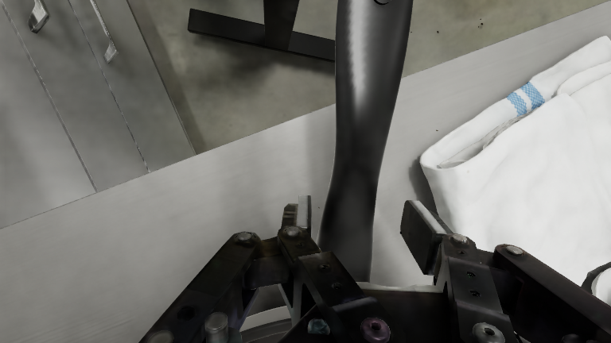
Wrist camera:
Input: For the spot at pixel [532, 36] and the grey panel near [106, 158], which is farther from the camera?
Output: The grey panel near [106, 158]
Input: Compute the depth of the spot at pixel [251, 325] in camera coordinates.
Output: 18 centimetres
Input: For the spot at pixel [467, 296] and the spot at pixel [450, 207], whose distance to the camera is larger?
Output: The spot at pixel [450, 207]
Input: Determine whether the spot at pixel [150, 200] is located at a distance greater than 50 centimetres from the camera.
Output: No
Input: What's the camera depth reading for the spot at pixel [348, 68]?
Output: 13 centimetres
